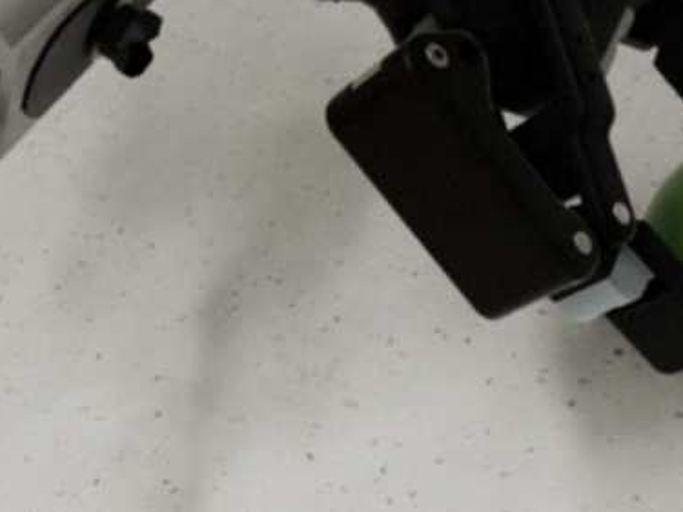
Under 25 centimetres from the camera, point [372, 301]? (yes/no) no
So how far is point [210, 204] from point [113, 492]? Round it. 14 centimetres
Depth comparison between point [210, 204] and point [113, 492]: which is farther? My answer is point [210, 204].
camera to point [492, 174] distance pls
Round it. Roughly 24 centimetres from the viewpoint.
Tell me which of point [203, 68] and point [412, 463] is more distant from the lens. Point [203, 68] is the more distant one.
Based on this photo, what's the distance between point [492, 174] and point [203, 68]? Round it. ~32 centimetres
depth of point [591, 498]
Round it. That's 31 centimetres.
